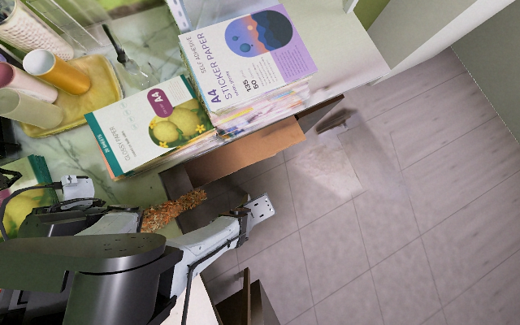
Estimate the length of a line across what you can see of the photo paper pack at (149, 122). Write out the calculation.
Physical size ≈ 21.9 cm
Edges: (135, 93), (164, 152)
Size in the image = √((164 - 135)² + (152 - 93)²) = 66 px
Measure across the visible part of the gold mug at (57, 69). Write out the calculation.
Physical size ≈ 8.2 cm
Edges: (50, 84), (63, 60)
Size in the image = √((63 - 50)² + (84 - 60)²) = 27 px
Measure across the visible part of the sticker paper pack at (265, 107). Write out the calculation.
Physical size ≈ 30.9 cm
Edges: (217, 128), (308, 89)
Size in the image = √((308 - 217)² + (128 - 89)²) = 99 px
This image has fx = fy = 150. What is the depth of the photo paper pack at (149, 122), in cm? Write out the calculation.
Depth = focal length × physical size / size in the image = 150 × 21.9 / 66 = 49.8 cm
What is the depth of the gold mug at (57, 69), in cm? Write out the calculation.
Depth = focal length × physical size / size in the image = 150 × 8.2 / 27 = 45.6 cm
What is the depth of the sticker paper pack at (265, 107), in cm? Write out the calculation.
Depth = focal length × physical size / size in the image = 150 × 30.9 / 99 = 46.8 cm
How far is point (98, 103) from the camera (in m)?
0.529
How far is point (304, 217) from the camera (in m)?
1.400
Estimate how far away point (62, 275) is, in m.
0.115
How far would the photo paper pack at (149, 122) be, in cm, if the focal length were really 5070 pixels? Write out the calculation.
Depth = focal length × physical size / size in the image = 5070 × 21.9 / 66 = 1682.3 cm
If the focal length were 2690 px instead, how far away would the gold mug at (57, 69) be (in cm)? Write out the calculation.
Depth = focal length × physical size / size in the image = 2690 × 8.2 / 27 = 817.0 cm
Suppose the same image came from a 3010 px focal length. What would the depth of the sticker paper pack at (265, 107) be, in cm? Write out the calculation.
Depth = focal length × physical size / size in the image = 3010 × 30.9 / 99 = 939.5 cm
